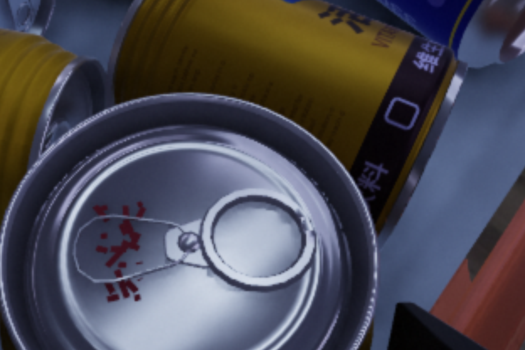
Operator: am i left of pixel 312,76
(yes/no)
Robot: yes
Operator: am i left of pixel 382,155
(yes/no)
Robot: yes
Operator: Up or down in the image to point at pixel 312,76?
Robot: up
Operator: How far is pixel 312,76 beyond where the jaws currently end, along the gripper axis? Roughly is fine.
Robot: 0.06 m
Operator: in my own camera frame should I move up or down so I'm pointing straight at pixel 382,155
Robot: up
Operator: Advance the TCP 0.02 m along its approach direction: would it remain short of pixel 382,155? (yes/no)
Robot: yes
